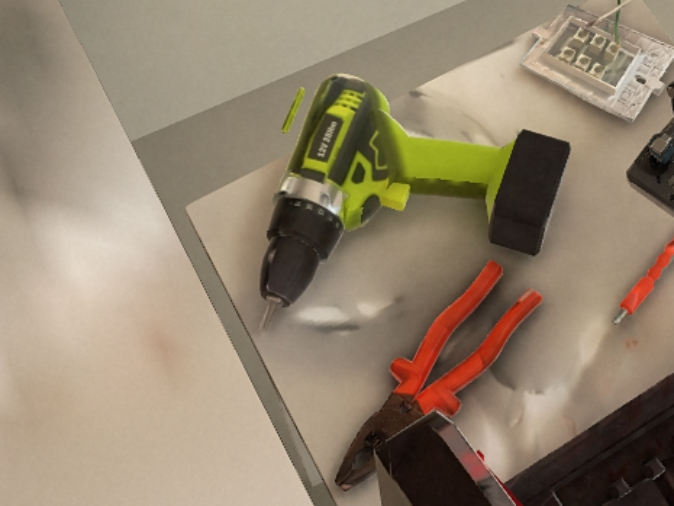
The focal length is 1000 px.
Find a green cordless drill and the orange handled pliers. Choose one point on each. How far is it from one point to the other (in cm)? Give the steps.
Green cordless drill: at (367, 160), depth ≈ 77.2 cm
Orange handled pliers: at (455, 316), depth ≈ 76.6 cm
Offset in the image plane ≈ 14.0 cm
Depth offset = 77.2 - 76.6 = 0.6 cm
Total distance = sqrt(offset in the image plane^2 + depth offset^2) = sqrt(14.0^2 + 0.6^2) = 14.0 cm
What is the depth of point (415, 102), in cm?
85.3
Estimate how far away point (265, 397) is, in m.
1.564
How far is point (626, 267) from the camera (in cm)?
80.2
